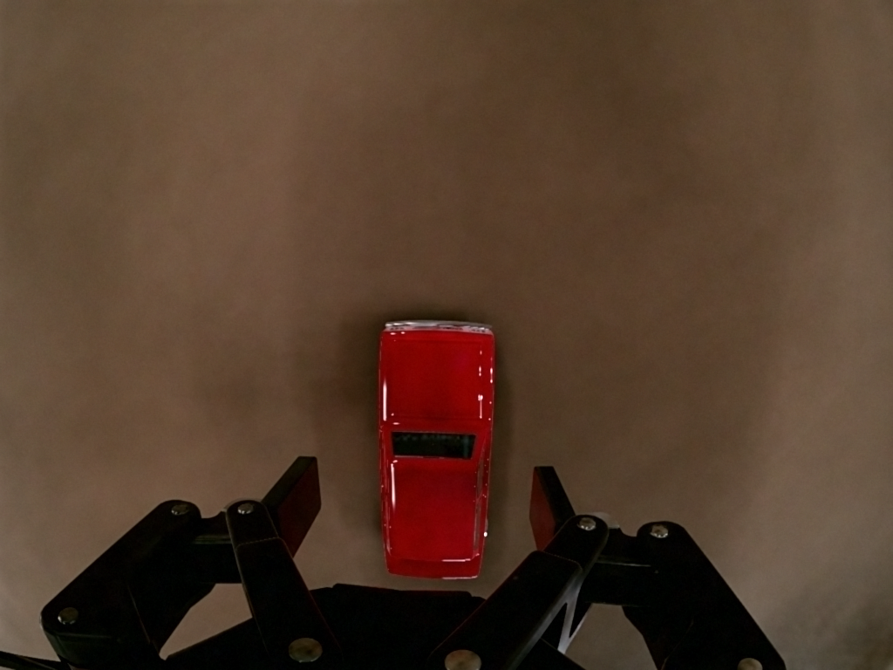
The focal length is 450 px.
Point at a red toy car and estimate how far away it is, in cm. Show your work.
Location: (431, 370)
Endpoints: (379, 449), (490, 449)
Size in the image = 490 − 379 = 111 px
Physical size ≈ 4.2 cm
Depth = focal length × physical size ÷ size in the image = 450 × 4.2 ÷ 111 = 17.0 cm
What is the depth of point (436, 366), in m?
0.161
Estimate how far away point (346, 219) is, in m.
0.179
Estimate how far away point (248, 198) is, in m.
0.178
